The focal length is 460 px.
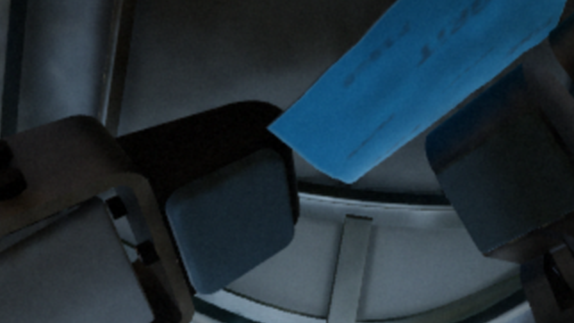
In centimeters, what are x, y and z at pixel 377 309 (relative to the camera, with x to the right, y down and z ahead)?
(3.1, 4.5, 14.6)

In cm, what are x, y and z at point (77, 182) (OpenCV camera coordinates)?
(-2.4, 0.2, 6.7)

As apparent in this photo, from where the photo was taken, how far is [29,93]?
125mm

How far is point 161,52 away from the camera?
0.132 m

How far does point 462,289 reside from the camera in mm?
145

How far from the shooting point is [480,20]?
0.286ft

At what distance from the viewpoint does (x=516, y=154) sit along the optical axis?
2.54 inches

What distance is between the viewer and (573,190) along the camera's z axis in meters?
0.059

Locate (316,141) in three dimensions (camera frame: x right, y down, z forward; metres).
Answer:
(0.007, -0.004, 0.083)

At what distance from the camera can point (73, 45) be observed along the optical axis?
12.7cm

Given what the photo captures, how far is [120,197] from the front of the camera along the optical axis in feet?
0.291

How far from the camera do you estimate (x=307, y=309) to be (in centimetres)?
14.6
